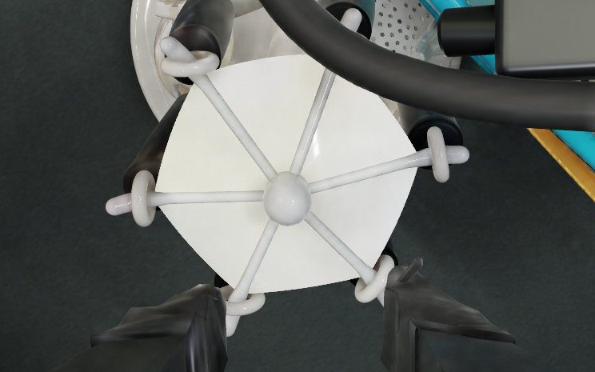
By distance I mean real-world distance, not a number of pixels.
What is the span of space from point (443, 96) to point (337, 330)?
1.159 feet

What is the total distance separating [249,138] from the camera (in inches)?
8.55

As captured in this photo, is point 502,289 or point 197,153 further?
point 502,289

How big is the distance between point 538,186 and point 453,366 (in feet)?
1.048

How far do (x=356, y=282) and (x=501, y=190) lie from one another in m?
0.205

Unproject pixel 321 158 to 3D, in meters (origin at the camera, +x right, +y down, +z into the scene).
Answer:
(0.005, -0.006, 0.218)

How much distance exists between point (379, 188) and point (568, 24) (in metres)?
0.119

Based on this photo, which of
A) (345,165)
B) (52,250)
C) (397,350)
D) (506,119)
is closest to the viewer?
(506,119)

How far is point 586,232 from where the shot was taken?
43.9cm

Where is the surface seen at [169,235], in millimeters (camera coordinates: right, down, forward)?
(-59, 23, 443)

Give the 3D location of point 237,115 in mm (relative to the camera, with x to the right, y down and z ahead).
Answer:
(-13, -16, 218)

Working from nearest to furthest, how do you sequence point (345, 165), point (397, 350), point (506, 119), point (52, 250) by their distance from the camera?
point (506, 119) → point (397, 350) → point (345, 165) → point (52, 250)

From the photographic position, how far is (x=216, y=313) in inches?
6.25

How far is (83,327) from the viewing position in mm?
459

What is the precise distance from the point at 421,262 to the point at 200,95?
0.080m

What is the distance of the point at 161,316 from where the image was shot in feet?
0.483

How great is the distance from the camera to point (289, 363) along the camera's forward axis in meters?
0.463

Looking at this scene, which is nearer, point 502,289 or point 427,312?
point 427,312

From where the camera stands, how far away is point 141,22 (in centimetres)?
40.3

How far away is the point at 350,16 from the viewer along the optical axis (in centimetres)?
21.2

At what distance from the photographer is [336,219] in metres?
0.225

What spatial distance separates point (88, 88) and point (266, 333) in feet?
0.460

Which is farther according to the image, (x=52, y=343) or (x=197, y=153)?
(x=52, y=343)
